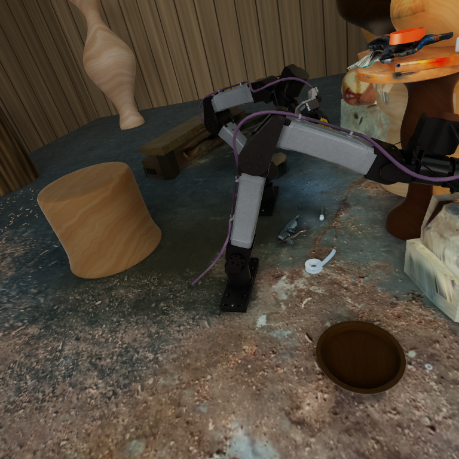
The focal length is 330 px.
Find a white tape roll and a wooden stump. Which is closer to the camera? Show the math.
White tape roll: pixel (308, 263), depth ≈ 90.0 cm
Wooden stump: pixel (106, 222), depth ≈ 102.0 cm
Compare the depths: 90.0 < 102.0
Closer to the camera: white tape roll
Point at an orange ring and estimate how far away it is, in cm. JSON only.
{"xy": [413, 33], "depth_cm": 65.4}
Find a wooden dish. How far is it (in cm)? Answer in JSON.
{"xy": [372, 357], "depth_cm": 63.8}
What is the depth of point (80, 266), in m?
1.094
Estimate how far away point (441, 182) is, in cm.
60.0
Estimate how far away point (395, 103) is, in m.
0.918
